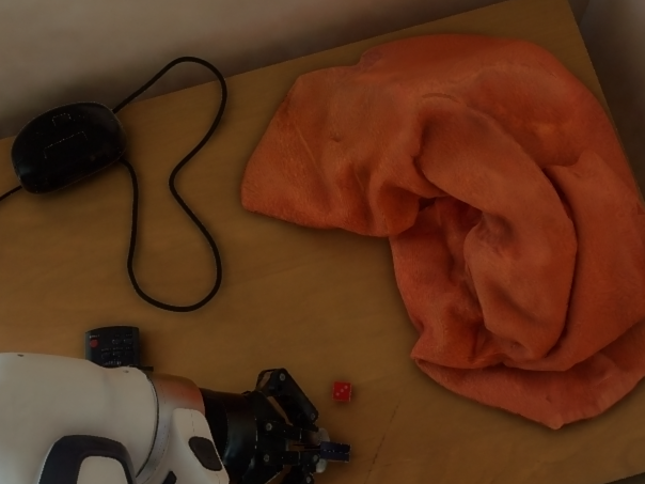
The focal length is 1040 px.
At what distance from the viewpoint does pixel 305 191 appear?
97.2cm

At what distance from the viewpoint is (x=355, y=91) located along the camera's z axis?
954 millimetres

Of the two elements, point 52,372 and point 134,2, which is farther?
point 134,2

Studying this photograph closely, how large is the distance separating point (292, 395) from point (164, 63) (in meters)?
0.37

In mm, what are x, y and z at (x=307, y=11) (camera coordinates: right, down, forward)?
(-15, -228, 1023)

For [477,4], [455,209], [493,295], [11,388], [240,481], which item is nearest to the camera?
[11,388]

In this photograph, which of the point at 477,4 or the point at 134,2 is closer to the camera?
the point at 134,2

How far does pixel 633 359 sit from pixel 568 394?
0.225ft

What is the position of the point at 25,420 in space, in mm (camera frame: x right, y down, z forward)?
(-198, 118, 693)

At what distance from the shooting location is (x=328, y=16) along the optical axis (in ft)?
3.43

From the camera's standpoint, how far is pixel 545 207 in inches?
33.97

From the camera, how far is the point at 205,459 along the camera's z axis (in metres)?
0.75

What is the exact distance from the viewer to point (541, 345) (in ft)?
2.94

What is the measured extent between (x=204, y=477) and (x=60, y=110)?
43.0cm

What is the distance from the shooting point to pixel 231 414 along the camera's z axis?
0.82 meters

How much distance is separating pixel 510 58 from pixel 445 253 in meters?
0.19

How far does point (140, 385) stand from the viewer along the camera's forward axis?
0.77 meters
